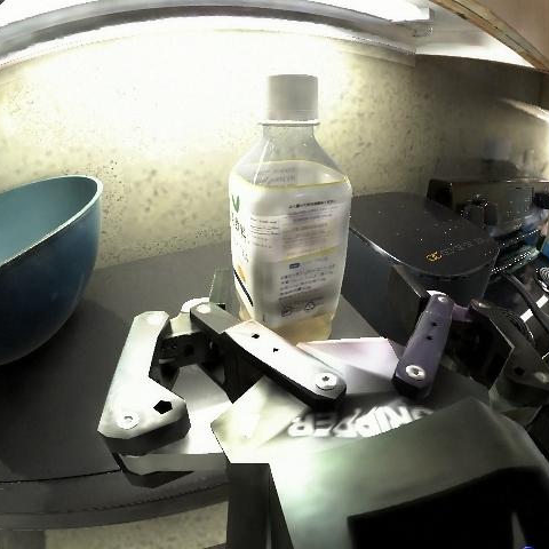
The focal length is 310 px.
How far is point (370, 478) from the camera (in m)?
0.036
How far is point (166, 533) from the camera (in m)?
0.192
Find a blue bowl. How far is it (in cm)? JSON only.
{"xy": [8, 291], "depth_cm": 16.6}
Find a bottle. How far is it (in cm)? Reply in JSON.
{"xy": [289, 295], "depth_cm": 16.7}
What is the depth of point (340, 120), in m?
0.469
